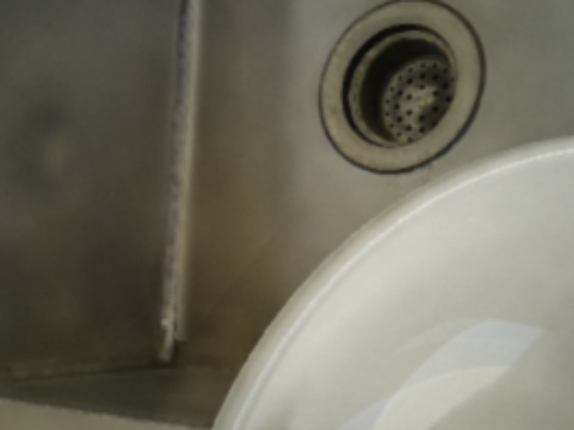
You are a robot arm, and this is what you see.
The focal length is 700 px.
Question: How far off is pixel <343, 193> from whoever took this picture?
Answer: Approx. 450mm.

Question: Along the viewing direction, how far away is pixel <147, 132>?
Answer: Approx. 508mm.

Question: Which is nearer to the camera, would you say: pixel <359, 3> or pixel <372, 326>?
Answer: Pixel <372, 326>.

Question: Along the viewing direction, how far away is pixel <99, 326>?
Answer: Approx. 464mm.

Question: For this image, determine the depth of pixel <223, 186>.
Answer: Approx. 504mm.

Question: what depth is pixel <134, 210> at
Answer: Approx. 494mm.

